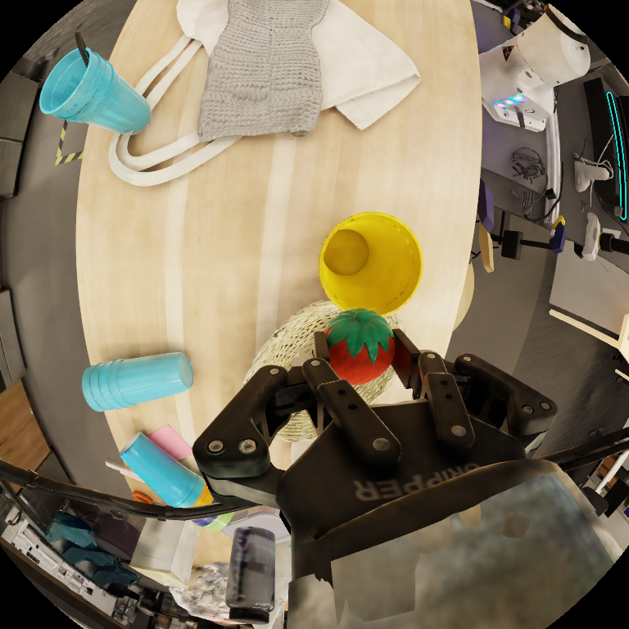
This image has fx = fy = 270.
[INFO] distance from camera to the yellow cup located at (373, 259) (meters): 0.307
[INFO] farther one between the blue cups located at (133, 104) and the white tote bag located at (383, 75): white tote bag
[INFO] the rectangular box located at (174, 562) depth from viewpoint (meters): 0.303
